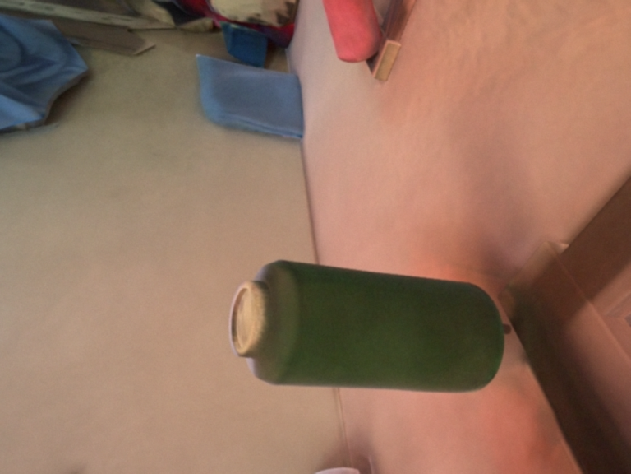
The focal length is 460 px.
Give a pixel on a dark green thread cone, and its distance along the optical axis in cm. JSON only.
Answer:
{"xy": [310, 332], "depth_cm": 14.2}

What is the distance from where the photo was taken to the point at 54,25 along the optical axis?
2.624 feet

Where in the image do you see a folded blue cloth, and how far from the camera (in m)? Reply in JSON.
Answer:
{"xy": [265, 107], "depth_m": 0.790}

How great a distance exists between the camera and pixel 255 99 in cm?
79.4

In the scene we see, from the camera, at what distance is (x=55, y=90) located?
0.638m

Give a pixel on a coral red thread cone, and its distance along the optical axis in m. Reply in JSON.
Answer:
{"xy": [348, 38], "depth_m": 0.429}

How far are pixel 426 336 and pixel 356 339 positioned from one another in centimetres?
3.0

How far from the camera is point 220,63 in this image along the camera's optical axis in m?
0.907

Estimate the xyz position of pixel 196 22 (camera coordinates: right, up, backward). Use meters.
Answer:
(-0.257, 0.464, -0.990)

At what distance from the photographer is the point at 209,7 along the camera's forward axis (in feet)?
3.139

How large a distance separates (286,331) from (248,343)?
1.4cm

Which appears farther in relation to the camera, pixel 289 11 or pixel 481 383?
pixel 289 11

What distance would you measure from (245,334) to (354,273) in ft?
0.146

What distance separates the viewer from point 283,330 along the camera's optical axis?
141 millimetres

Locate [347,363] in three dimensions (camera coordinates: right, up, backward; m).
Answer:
(0.011, -0.042, -0.151)

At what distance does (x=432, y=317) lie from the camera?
168 mm

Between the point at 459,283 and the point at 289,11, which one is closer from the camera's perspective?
the point at 459,283

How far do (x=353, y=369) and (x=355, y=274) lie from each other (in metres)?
0.033

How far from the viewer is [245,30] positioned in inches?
39.47

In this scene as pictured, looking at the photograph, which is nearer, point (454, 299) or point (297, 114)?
point (454, 299)
